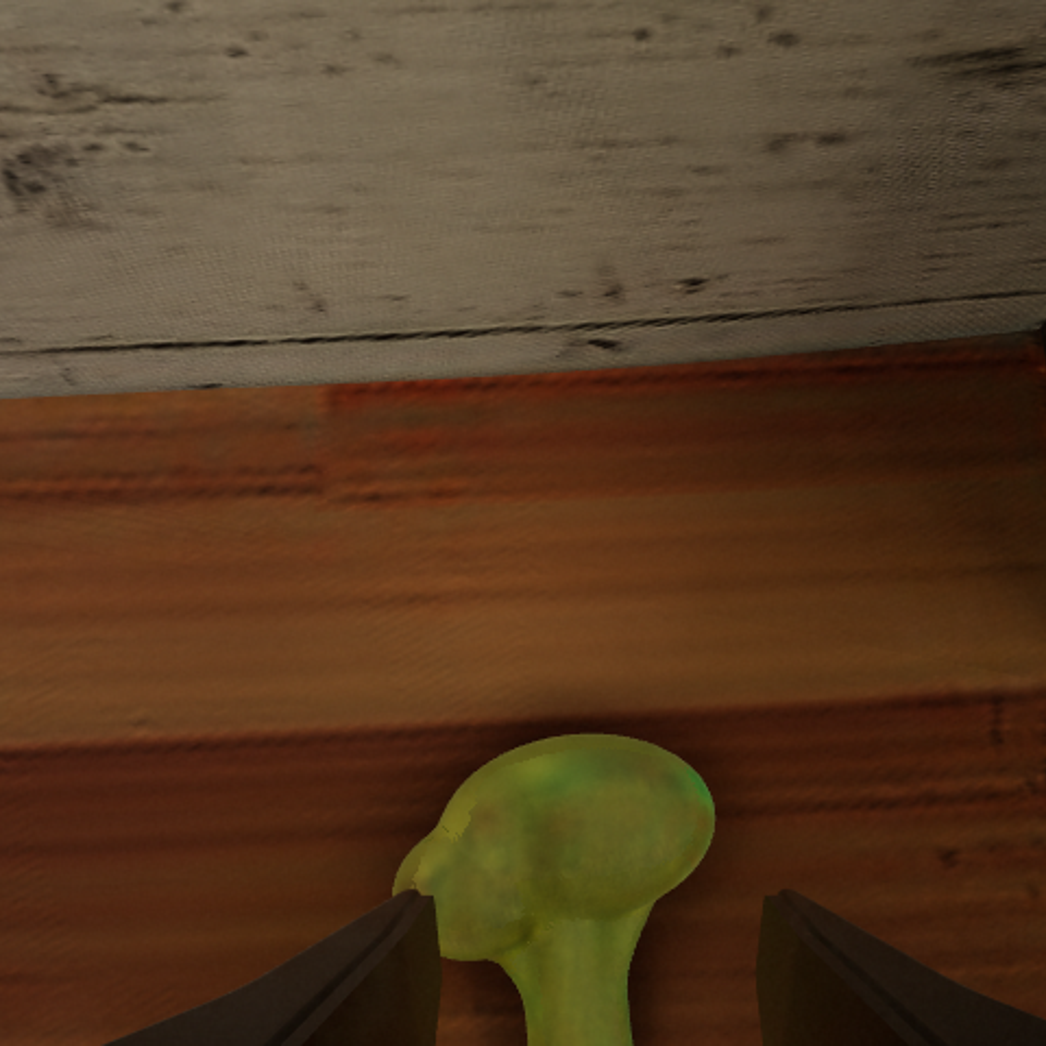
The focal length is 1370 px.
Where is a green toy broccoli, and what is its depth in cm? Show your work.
Position in the image: (534, 864)
Edge pixels: (431, 832), (646, 916)
Size in pixels = sqrt((646 - 431)^2 + (916 - 832)^2) = 231 px
Actual size ≈ 2.6 cm
Distance from the camera = focal length * actual size / size in pixels = 1370 * 2.6 / 231 = 15.4 cm
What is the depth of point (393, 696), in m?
0.175
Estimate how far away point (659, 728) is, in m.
0.174
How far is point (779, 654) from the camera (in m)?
0.177
